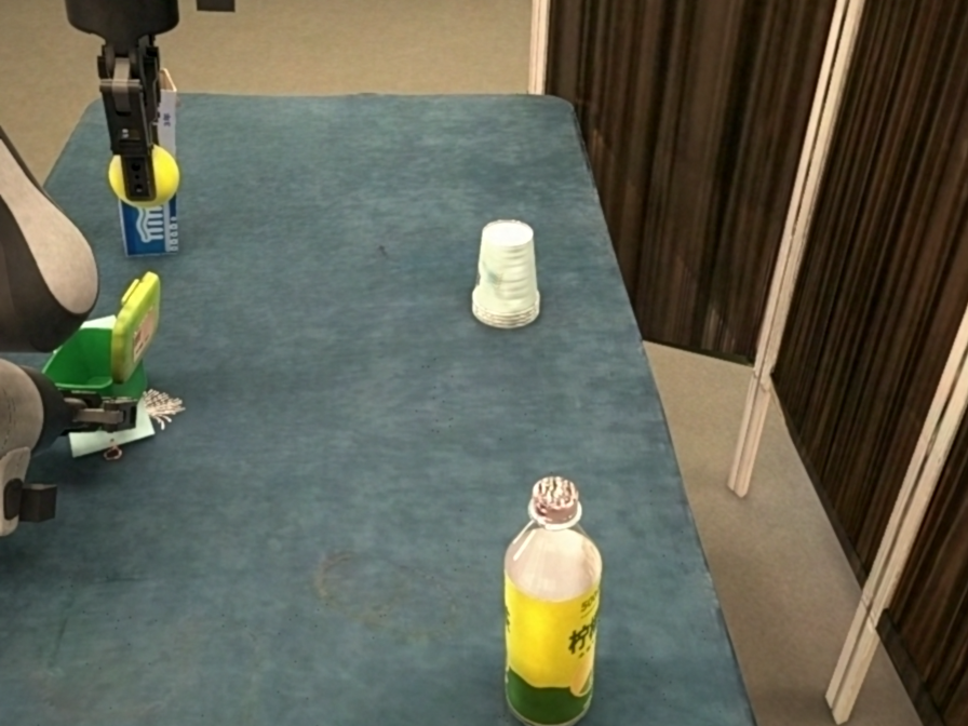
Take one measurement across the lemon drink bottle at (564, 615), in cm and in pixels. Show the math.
Real size ~ 5.9 cm
Endpoints: (505, 615), (597, 615)
Size in pixels = 597 - 505 = 92 px
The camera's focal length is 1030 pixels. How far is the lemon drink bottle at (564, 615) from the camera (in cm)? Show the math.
Depth = focal length * real size / size in pixels = 1030 * 5.9 / 92 = 66.1 cm
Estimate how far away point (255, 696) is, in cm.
73.1
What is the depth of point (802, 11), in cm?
141.0
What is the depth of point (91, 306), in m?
0.682
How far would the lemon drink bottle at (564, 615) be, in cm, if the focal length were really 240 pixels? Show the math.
Depth = focal length * real size / size in pixels = 240 * 5.9 / 92 = 15.4 cm
